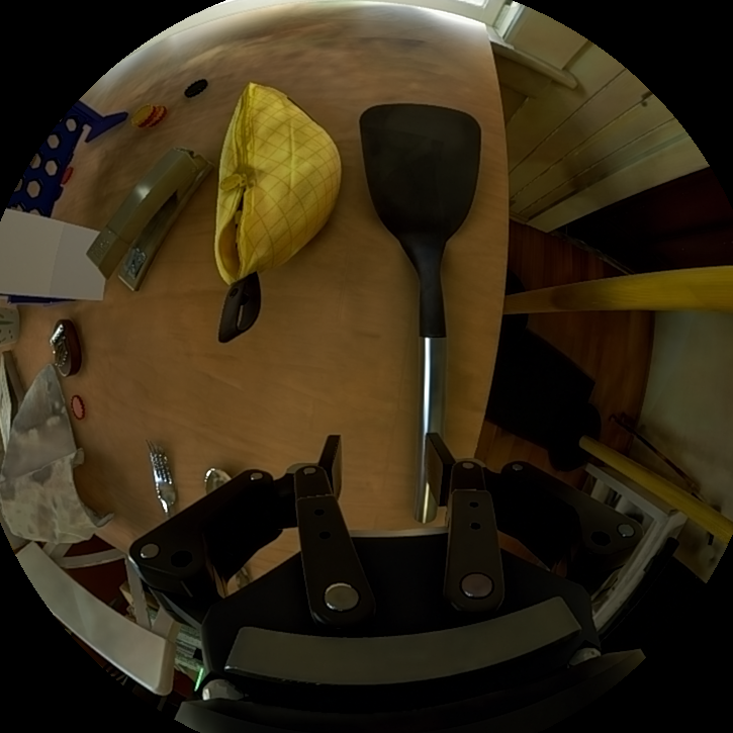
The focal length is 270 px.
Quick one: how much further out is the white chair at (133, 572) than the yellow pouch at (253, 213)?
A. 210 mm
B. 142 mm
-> B. 142 mm
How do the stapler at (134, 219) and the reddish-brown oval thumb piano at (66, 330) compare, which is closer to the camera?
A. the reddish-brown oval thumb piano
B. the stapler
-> B. the stapler
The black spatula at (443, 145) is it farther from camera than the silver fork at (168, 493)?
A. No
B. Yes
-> A. No
